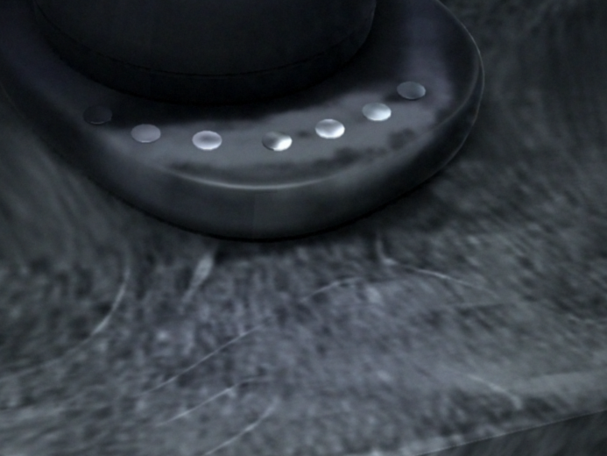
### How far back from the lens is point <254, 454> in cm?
68.4 centimetres

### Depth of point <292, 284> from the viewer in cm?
74.9 centimetres

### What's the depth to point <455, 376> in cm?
71.7 centimetres

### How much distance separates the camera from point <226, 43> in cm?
76.1 centimetres

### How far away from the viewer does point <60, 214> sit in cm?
77.3 centimetres

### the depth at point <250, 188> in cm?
74.6 centimetres

